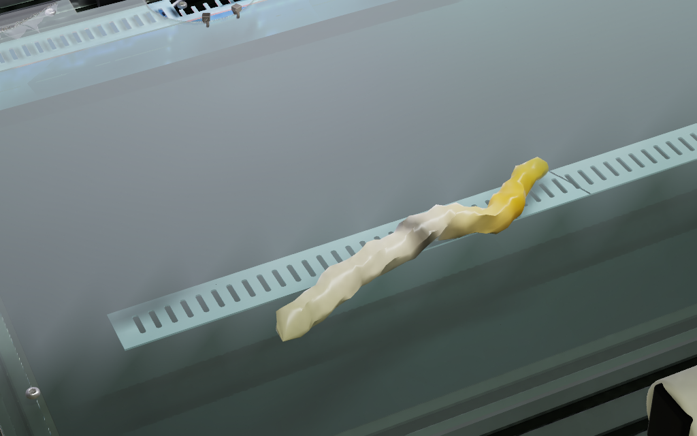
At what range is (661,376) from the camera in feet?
3.09

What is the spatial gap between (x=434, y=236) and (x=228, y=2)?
39.8cm

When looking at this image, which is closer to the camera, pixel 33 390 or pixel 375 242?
pixel 33 390

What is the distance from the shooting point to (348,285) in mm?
974

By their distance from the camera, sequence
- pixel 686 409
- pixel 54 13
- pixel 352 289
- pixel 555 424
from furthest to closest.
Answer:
pixel 54 13 > pixel 352 289 > pixel 555 424 > pixel 686 409

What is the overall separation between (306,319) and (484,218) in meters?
0.15

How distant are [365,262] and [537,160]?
16.3cm

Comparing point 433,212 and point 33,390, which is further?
point 433,212

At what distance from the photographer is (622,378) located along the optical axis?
931mm

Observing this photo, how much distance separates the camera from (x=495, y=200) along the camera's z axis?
1.03 meters

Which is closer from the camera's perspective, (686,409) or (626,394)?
(686,409)

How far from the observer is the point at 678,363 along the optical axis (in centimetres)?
94.1

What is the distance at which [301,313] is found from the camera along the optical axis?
950mm

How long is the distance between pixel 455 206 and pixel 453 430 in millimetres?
184

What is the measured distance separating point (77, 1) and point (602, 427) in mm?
625

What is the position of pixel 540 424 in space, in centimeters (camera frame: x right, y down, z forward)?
(11.7, 12.6, 91.5)

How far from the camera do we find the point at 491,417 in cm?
90.8

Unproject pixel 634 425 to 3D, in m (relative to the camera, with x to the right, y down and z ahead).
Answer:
(0.173, 0.126, 0.909)

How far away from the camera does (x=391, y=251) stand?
99.3 centimetres

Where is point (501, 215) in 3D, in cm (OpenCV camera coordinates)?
(10.5, -0.2, 102.5)

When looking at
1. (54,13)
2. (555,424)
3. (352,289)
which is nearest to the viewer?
(555,424)

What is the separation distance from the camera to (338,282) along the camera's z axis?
97.3cm

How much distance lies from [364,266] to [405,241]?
3.6cm
